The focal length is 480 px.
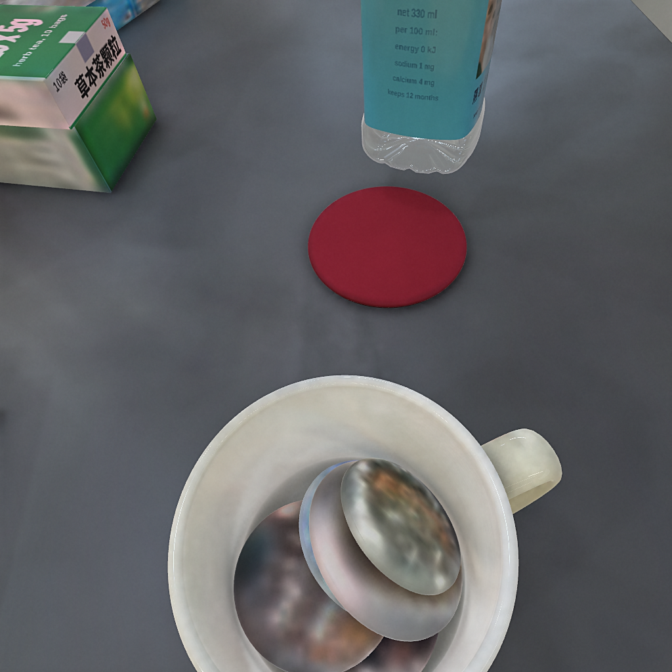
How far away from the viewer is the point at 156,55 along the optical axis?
39.8 cm

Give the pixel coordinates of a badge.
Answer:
(403, 538)

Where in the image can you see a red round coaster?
[348,240]

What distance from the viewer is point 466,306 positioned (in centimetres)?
24.9

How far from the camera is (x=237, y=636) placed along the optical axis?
15.0cm

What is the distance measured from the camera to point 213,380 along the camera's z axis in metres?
0.234

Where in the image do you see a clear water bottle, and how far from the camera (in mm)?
(443, 80), 214 mm

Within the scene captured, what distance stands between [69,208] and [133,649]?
25.2 centimetres

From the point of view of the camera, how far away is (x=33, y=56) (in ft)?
0.852

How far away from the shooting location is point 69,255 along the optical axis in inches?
11.17

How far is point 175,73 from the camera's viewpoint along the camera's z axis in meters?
0.382

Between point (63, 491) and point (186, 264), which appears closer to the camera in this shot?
point (63, 491)

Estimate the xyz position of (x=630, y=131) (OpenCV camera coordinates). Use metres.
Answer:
(0.191, -0.132, 0.314)

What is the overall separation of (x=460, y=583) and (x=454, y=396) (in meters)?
0.082

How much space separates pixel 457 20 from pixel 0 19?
26.9cm

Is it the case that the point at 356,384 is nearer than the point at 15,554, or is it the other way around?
the point at 356,384

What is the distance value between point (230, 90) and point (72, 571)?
329mm

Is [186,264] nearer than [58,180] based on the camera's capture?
Yes

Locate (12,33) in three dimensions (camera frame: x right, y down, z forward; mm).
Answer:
(-184, -172, 275)

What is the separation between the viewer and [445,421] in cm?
12.2
